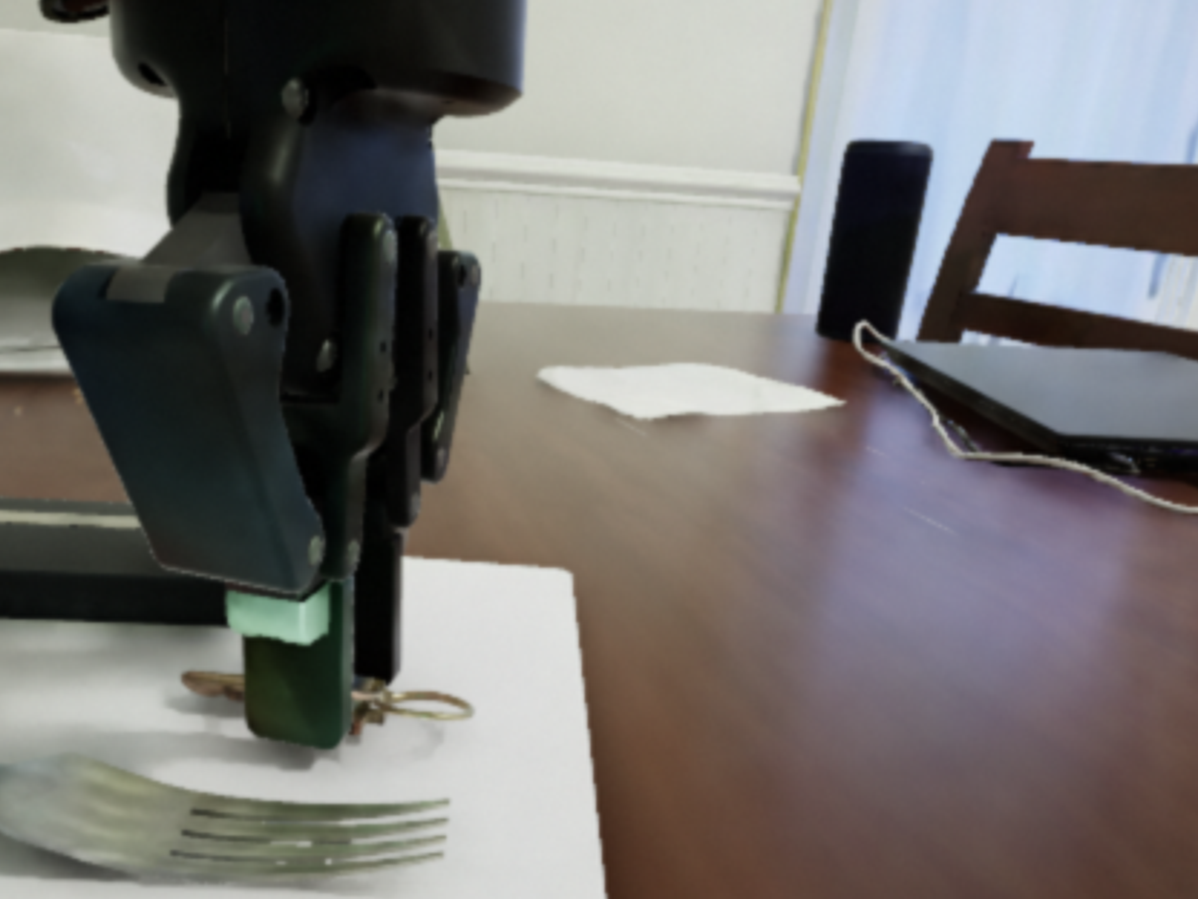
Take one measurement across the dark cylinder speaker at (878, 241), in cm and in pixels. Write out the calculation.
Actual size: about 7.6 cm
Edges: (829, 233), (915, 247)
Apparent size = sqrt((915 - 829)^2 + (247 - 233)^2) = 87 px
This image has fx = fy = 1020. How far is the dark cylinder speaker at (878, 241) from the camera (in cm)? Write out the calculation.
Depth = focal length * actual size / apparent size = 1020 * 7.6 / 87 = 89.1 cm
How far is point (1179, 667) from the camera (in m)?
0.31
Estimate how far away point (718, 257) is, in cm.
174.5
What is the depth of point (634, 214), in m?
1.69
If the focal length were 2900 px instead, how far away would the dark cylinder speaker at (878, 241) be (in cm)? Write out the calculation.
Depth = focal length * actual size / apparent size = 2900 * 7.6 / 87 = 253.3 cm
